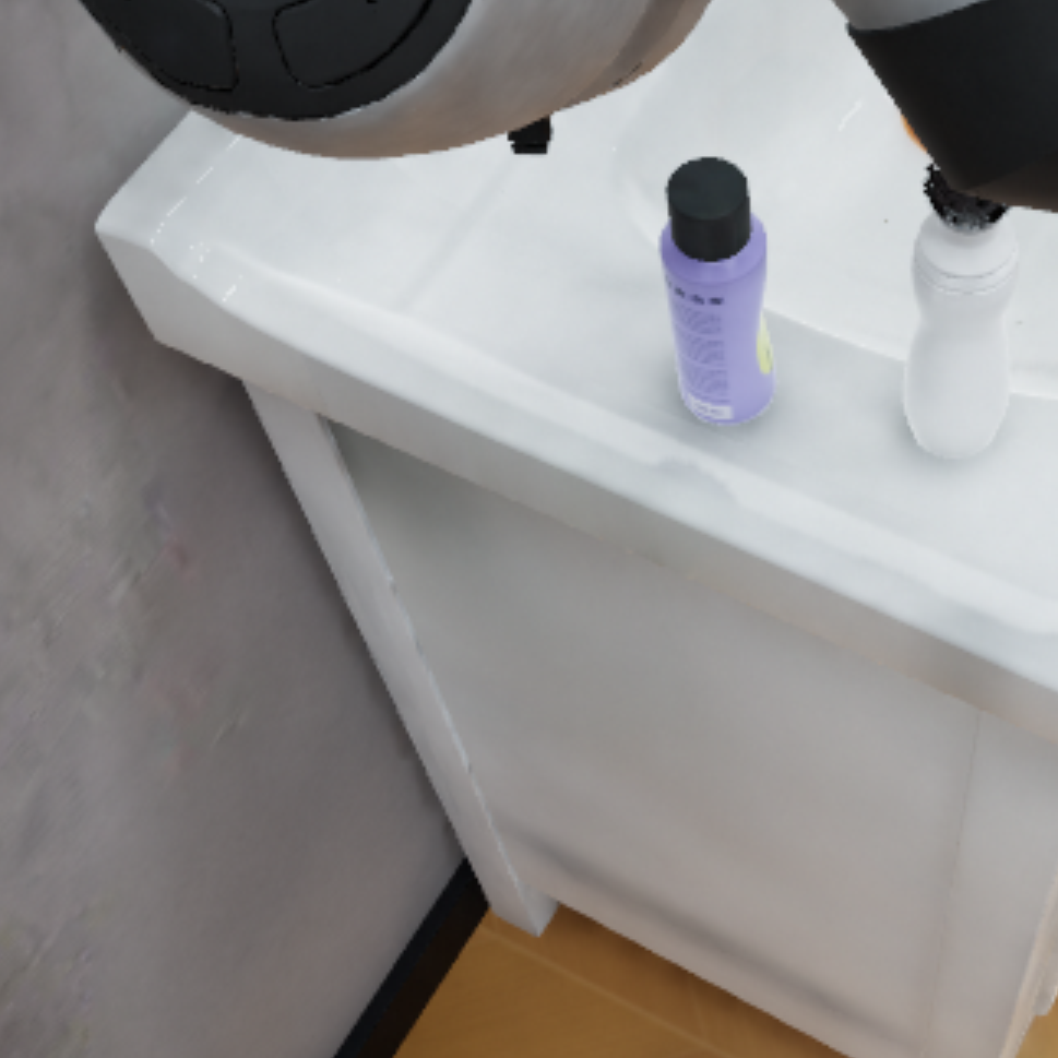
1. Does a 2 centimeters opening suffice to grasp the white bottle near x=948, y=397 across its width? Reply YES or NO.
NO
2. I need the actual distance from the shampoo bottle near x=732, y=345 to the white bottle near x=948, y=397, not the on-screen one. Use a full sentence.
In the real scene, the shampoo bottle near x=732, y=345 and the white bottle near x=948, y=397 are separated by 9.0 centimeters, point to point.
